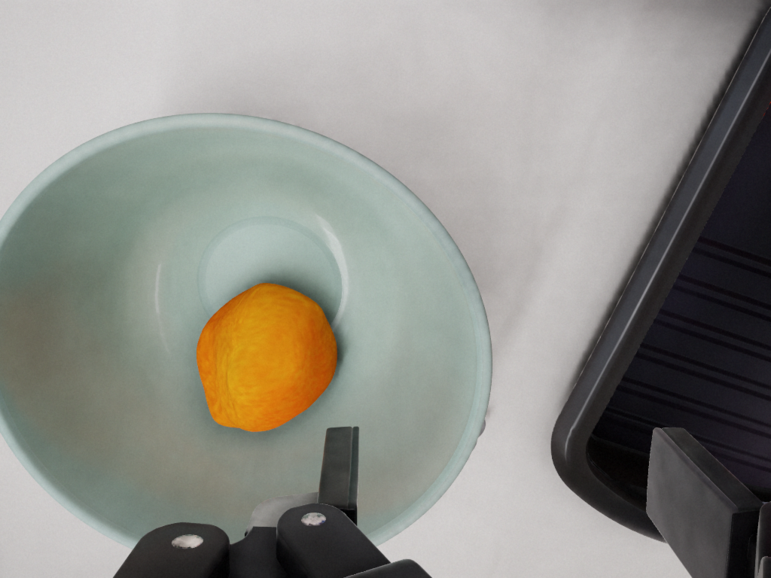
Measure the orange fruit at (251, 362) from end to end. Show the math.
Real size ≈ 5.6 cm
Edge pixels: (203, 387), (329, 324)
Apparent size = √((329 − 203)² + (387 − 324)²) = 141 px
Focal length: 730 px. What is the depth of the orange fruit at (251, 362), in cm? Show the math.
Distance from the camera = focal length × real size ÷ apparent size = 730 × 5.6 ÷ 141 = 29.0 cm
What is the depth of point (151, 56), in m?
0.285
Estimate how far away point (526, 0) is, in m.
0.275
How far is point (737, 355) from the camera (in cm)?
32.7
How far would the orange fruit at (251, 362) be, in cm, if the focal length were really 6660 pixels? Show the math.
Distance from the camera = focal length × real size ÷ apparent size = 6660 × 5.6 ÷ 141 = 264.5 cm
